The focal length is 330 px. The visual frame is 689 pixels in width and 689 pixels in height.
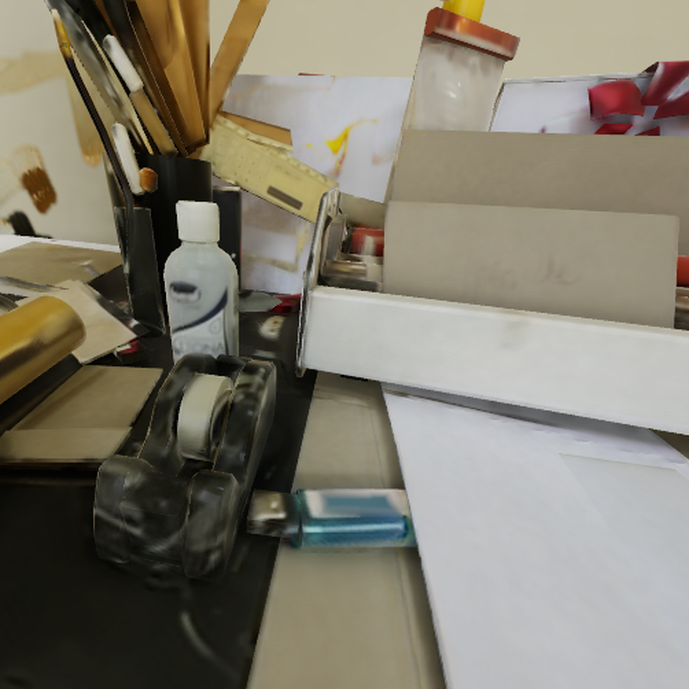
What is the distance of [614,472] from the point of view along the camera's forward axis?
6.89 inches

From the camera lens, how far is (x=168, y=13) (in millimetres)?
253

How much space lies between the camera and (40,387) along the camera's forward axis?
0.161 meters

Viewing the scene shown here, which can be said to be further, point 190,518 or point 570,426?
point 570,426

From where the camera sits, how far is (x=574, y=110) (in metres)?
0.345

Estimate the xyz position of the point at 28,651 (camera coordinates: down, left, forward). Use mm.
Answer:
(84, 86, 56)

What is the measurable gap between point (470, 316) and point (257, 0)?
364mm

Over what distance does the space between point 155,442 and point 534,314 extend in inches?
7.12

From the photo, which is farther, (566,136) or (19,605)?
(566,136)

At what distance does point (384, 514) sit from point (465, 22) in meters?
0.315

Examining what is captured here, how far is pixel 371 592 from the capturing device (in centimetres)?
9.6

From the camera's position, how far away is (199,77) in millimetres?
270

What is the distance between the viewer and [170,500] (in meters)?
0.082

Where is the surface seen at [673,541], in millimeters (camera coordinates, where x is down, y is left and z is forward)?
(79, -116, 139)

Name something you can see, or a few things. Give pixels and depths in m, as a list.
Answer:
- small white capped bottle [191, 280]: 0.163 m
- black tape dispenser [164, 509]: 0.078 m

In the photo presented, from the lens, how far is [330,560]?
103mm
